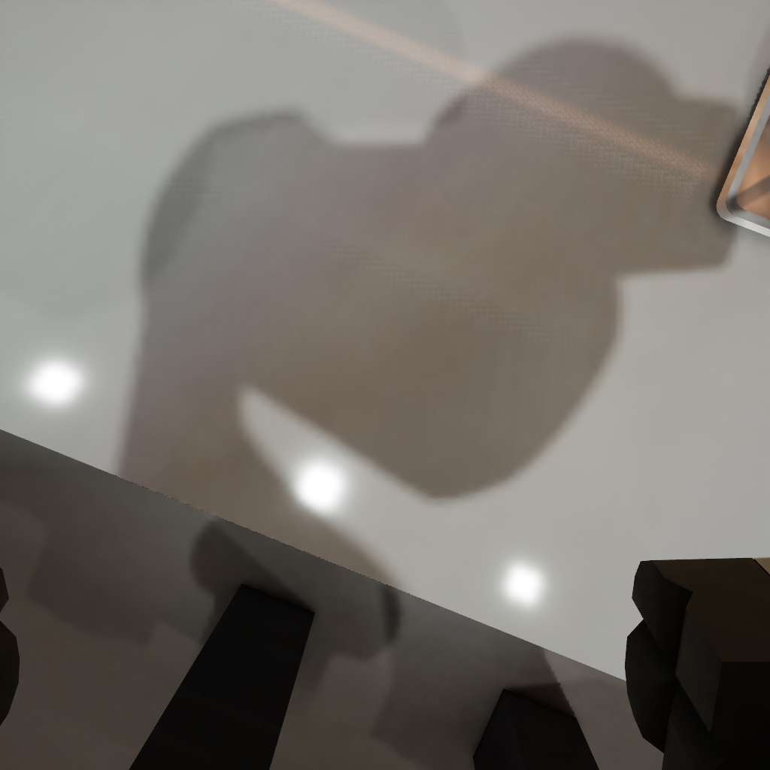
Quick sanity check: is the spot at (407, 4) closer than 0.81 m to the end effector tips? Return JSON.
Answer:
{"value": true}
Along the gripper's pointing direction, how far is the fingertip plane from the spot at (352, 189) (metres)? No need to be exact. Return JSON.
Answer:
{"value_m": 0.29}
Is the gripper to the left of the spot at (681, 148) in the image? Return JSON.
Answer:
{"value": true}
